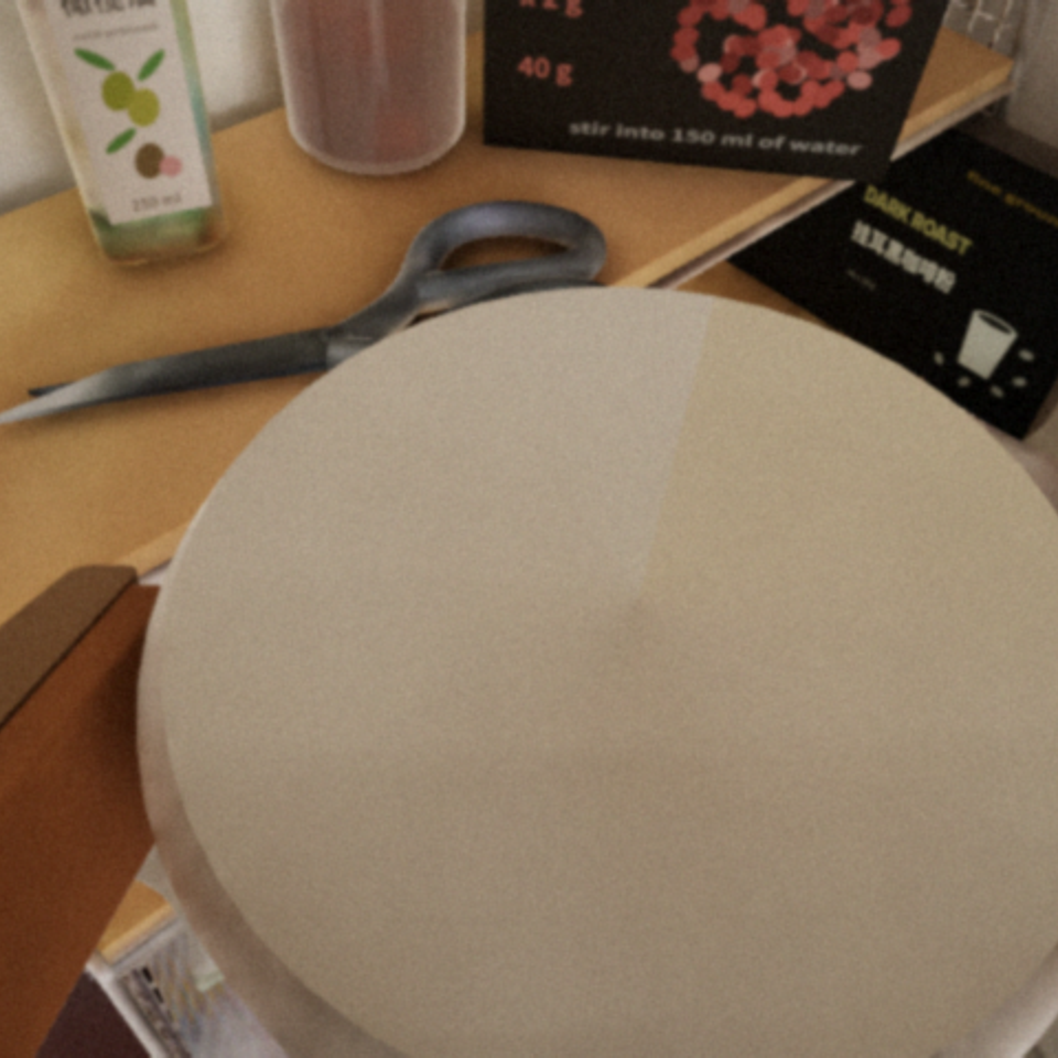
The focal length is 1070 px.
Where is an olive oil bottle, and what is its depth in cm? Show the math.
Pixel: (84, 60)
Edges: (61, 135), (206, 106)
Size in the image = sqrt((206 - 61)^2 + (135 - 106)^2) = 148 px
Physical size: about 4.1 cm
Depth = focal length * physical size / size in the image = 1070 * 4.1 / 148 = 29.6 cm
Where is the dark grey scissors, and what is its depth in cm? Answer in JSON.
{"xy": [576, 265], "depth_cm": 34.0}
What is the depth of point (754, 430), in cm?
6.1
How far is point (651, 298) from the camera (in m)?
0.068
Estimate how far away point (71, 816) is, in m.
0.052
